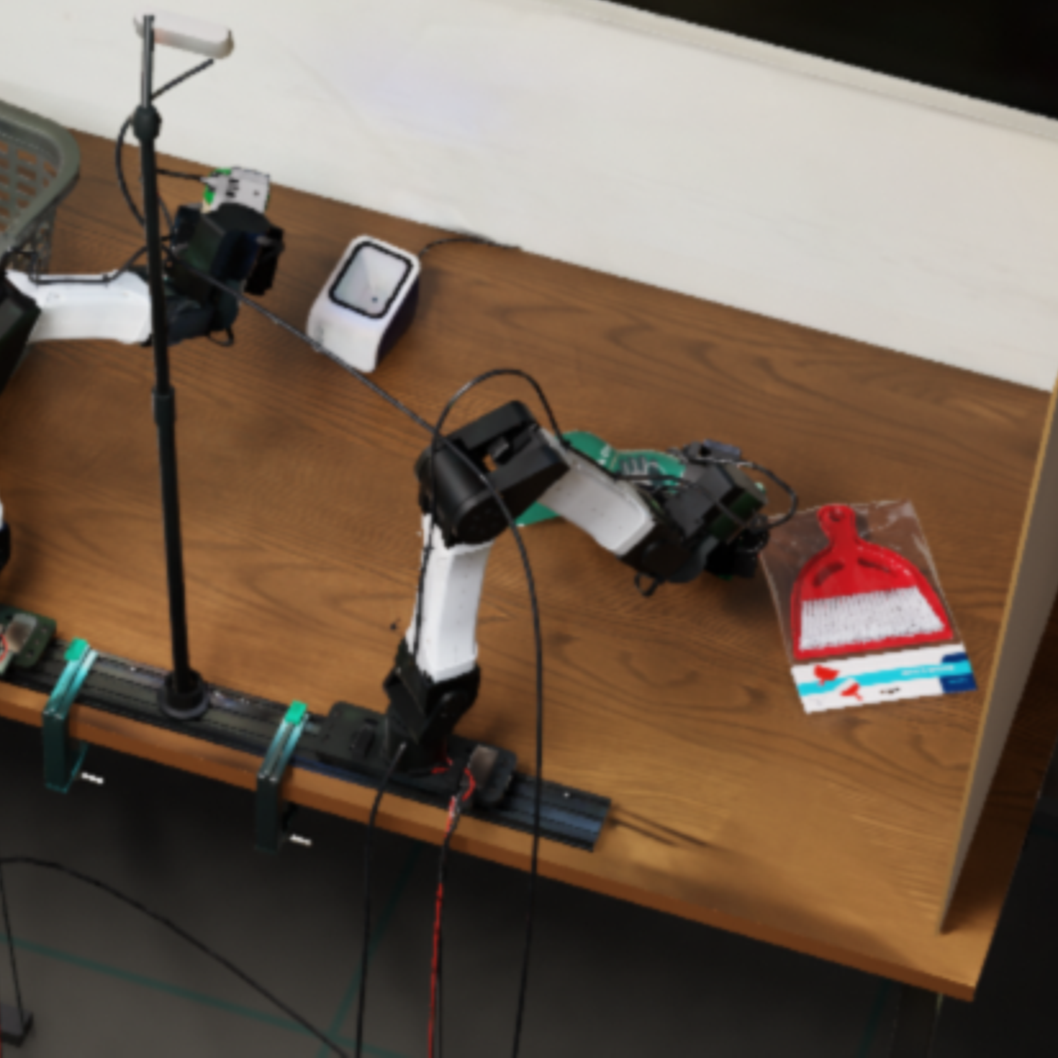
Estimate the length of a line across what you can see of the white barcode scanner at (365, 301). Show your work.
True size ~ 10.8 cm
Edge pixels: (329, 279), (410, 328)
Apparent size = sqrt((410 - 329)**2 + (328 - 279)**2) = 95 px
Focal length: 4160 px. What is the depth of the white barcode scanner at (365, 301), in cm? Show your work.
Depth = focal length * true size / apparent size = 4160 * 10.8 / 95 = 472.9 cm
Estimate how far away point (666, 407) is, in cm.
464.2
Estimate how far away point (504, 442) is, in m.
3.975
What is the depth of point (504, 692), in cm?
433.8
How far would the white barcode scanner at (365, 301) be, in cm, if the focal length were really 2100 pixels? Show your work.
Depth = focal length * true size / apparent size = 2100 * 10.8 / 95 = 238.7 cm
